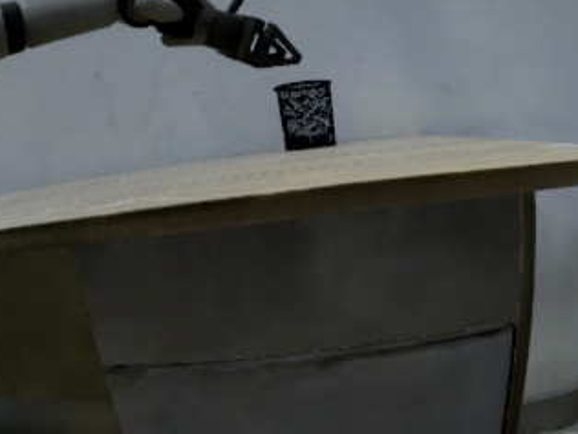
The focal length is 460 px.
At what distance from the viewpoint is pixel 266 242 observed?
1.058 feet

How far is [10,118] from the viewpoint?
2.603 ft

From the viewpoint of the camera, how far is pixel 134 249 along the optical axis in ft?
1.059

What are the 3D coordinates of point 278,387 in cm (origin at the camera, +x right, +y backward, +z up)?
(-0.7, -34.3, -13.3)

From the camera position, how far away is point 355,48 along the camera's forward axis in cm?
78.3

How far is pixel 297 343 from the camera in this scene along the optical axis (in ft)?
1.105

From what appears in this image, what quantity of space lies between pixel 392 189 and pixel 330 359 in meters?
0.175

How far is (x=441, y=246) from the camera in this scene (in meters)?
0.324

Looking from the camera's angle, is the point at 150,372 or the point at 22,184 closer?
the point at 150,372

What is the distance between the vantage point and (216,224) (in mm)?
217

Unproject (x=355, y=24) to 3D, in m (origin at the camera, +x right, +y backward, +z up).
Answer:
(0.125, -0.775, 0.347)

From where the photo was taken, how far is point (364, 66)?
789 millimetres

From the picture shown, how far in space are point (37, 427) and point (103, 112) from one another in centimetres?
77.7

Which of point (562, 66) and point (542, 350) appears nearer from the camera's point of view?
point (562, 66)

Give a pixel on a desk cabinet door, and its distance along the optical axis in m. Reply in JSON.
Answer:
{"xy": [352, 420], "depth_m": 0.351}

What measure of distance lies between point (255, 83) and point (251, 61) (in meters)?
0.191

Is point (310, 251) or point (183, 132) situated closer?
point (310, 251)

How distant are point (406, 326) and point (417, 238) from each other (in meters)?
0.069
